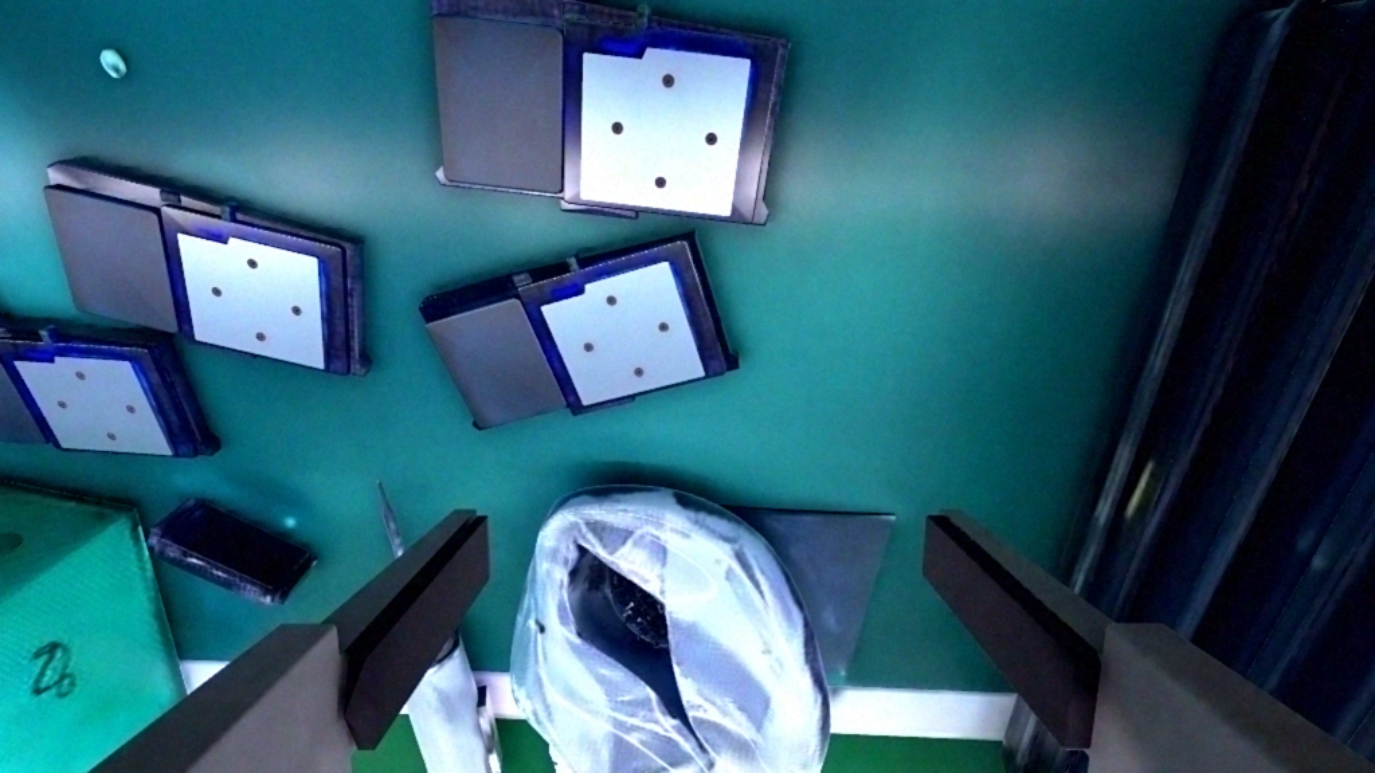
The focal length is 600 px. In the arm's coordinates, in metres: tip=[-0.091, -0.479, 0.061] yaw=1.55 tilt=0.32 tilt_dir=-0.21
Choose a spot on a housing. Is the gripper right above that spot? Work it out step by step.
Housing: at (639, 305)
Going straight down, the gripper lands at: (720, 290)
Gap right in the image ≈ -0.031 m
Gap up in the image ≈ -0.003 m
Image right, in the arm's axes = (cos(yaw), sin(yaw)) = (cos(1.55), sin(1.55)) = (0.021, 1.000)
Image up, in the arm's axes = (-sin(yaw), cos(yaw)) = (-1.000, 0.021)
Move = gap right × image right + gap up × image up = -0.031 × (0.021, 1.000) + (-0.003) × (-1.000, 0.021) = (0.002, -0.031) m
New position = tip + move = (-0.091, -0.479) + (0.002, -0.031) = (-0.089, -0.510) m
Length of the move = √(0.002² + (-0.031)²) = 0.031 m
Lined up (within 0.02 m)? 0.031 ≥ 0.02, so no
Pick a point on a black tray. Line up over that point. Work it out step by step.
Black tray: at (1292, 350)
Going straight down, the gripper lands at: (720, 290)
Gap right in the image ≈ 0.160 m
Gap up in the image ≈ 0.011 m, after correcting for the viewing angle (in raw pixels, the point is below the landing spot)
Image right, in the arm's axes = (cos(yaw), sin(yaw)) = (cos(1.55), sin(1.55)) = (0.021, 1.000)
Image up, in the arm's axes = (-sin(yaw), cos(yaw)) = (-1.000, 0.021)
Move = gap right × image right + gap up × image up = 0.160 × (0.021, 1.000) + 0.011 × (-1.000, 0.021) = (-0.008, 0.160) m
New position = tip + move = (-0.091, -0.479) + (-0.008, 0.160) = (-0.099, -0.319) m
Length of the move = √((-0.008)² + 0.160²) = 0.160 m
Lined up before the move (within 0.02 m)? 0.160 ≥ 0.02, so no
